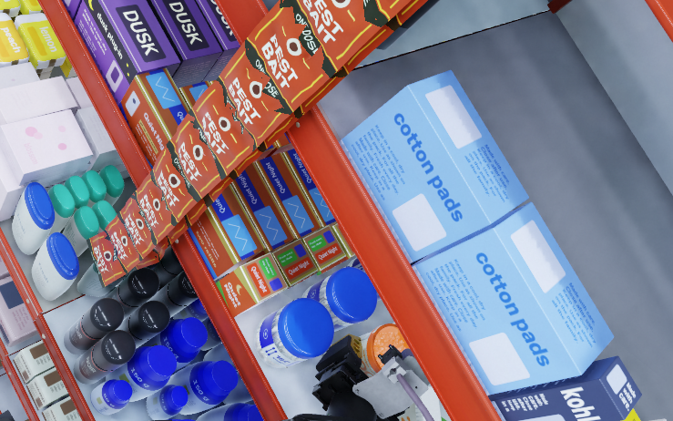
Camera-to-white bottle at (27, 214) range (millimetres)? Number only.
923
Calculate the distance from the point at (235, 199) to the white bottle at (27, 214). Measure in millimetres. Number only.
352
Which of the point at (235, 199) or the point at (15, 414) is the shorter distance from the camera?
point at (235, 199)
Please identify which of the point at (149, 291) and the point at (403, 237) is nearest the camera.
point at (403, 237)
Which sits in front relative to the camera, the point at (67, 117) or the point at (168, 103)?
point at (168, 103)
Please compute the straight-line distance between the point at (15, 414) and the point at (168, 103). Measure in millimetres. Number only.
1057
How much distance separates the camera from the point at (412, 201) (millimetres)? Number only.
529
